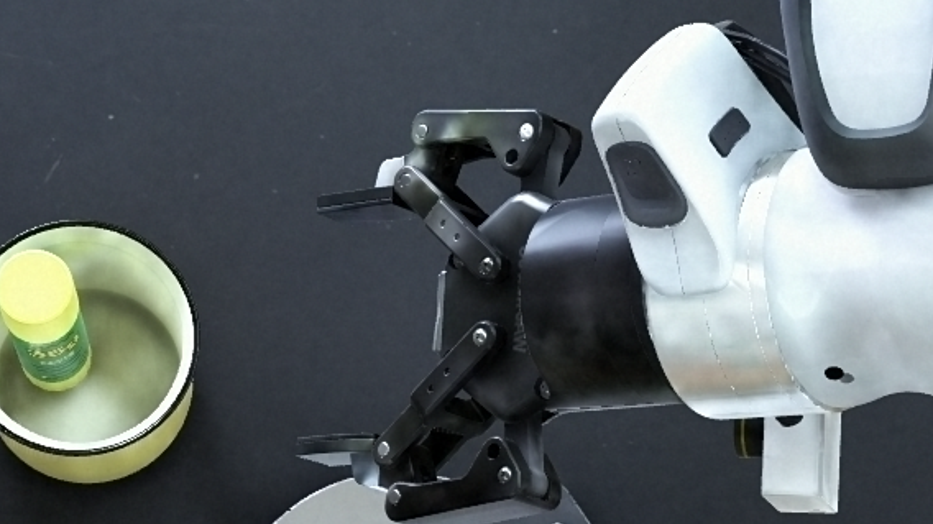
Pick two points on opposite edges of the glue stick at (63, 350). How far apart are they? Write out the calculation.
Actual size ≈ 2.8 cm
Edge pixels: (21, 364), (88, 343)
Size in pixels = √((88 - 21)² + (364 - 343)²) = 70 px
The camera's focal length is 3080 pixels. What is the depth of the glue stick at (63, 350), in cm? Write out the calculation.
Distance = focal length · actual size / size in pixels = 3080 · 2.8 / 70 = 123.2 cm
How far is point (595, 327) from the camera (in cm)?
103.1
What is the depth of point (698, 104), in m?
0.999
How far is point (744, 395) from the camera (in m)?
1.007
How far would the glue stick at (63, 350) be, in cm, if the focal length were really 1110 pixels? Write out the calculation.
Distance = focal length · actual size / size in pixels = 1110 · 2.8 / 70 = 44.4 cm
